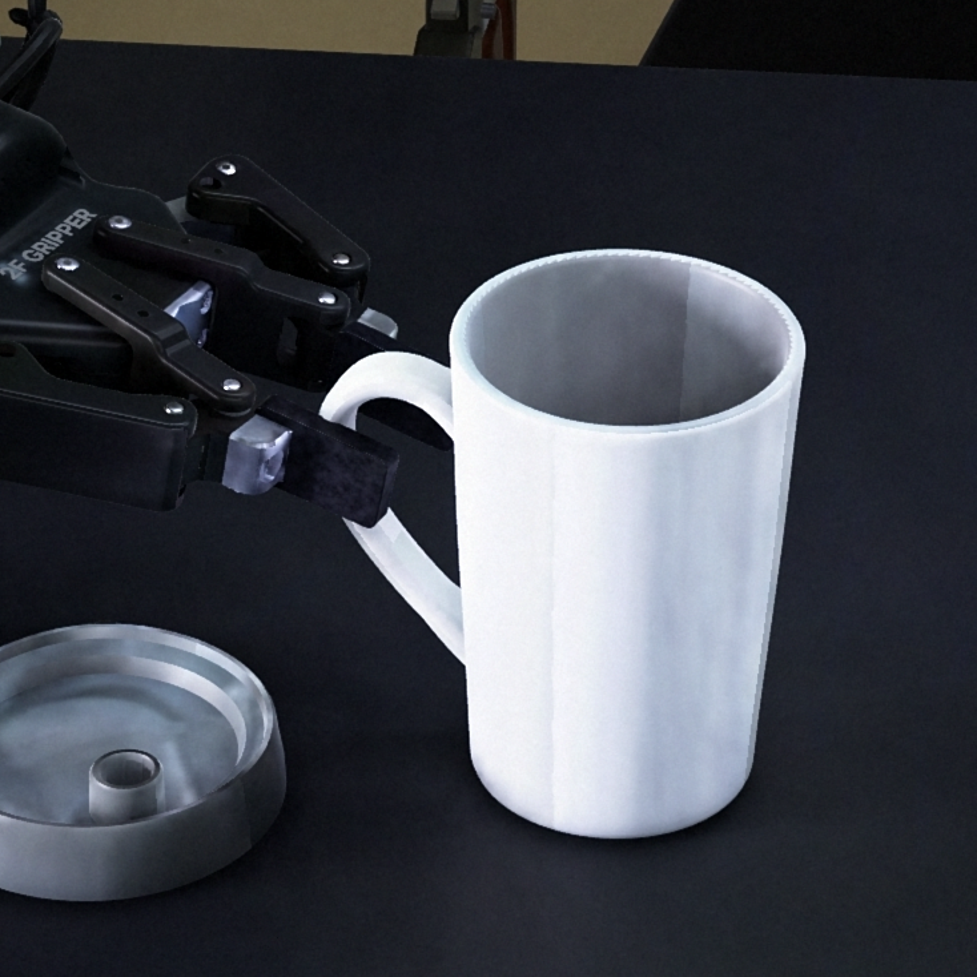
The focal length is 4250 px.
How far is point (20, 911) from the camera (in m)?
1.02
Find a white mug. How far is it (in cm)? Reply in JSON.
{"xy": [592, 403], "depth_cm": 107.2}
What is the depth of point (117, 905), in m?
1.03
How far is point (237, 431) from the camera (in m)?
1.05
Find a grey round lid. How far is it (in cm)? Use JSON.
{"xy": [91, 742], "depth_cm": 106.7}
